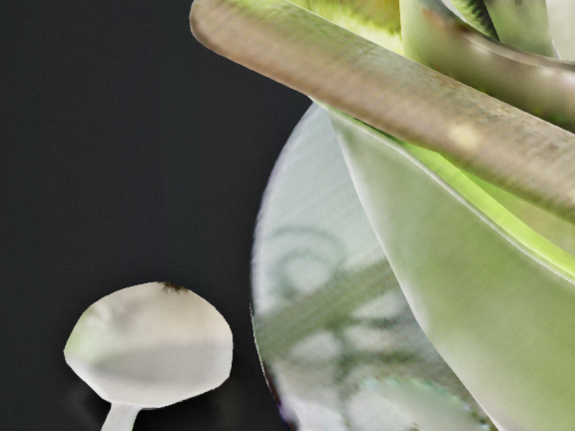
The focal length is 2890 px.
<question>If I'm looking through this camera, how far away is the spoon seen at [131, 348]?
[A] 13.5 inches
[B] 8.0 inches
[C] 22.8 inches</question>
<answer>C</answer>
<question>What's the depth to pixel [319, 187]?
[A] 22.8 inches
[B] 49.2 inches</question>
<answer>A</answer>
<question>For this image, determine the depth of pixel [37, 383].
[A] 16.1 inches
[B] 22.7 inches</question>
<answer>B</answer>
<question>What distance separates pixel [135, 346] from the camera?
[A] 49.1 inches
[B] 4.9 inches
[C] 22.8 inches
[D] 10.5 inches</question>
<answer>C</answer>
